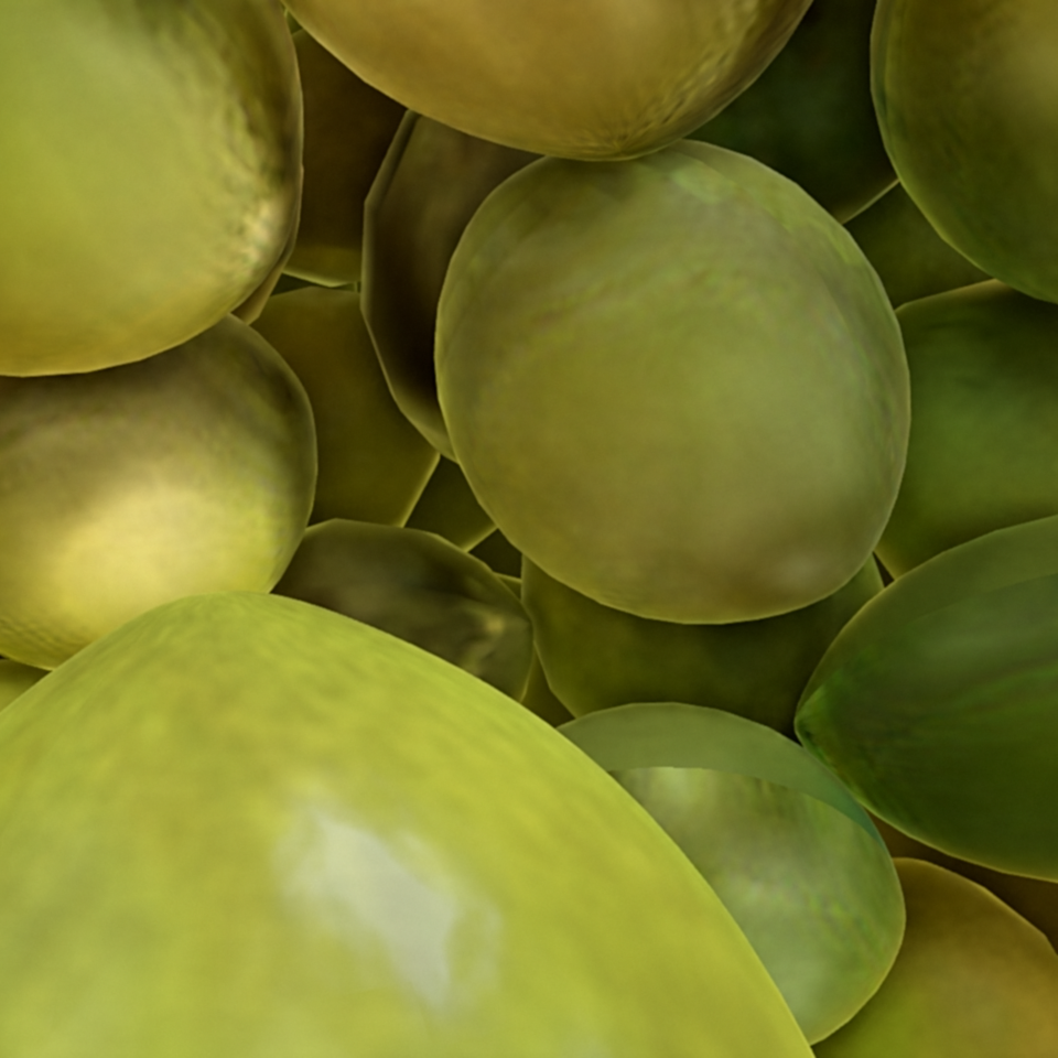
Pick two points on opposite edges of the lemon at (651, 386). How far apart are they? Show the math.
Real size ≈ 5.0 cm
Endpoints: (443, 413), (905, 355)
Size in pixels = √((905 - 443)² + (413 - 355)²) = 466 px
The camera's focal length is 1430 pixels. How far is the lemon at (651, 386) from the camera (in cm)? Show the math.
Distance = focal length × real size / size in pixels = 1430 × 5.0 / 466 = 15.3 cm
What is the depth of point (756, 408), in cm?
14.3
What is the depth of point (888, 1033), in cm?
17.3
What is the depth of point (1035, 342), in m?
0.185
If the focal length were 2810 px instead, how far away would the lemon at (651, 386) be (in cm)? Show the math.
Distance = focal length × real size / size in pixels = 2810 × 5.0 / 466 = 30.2 cm
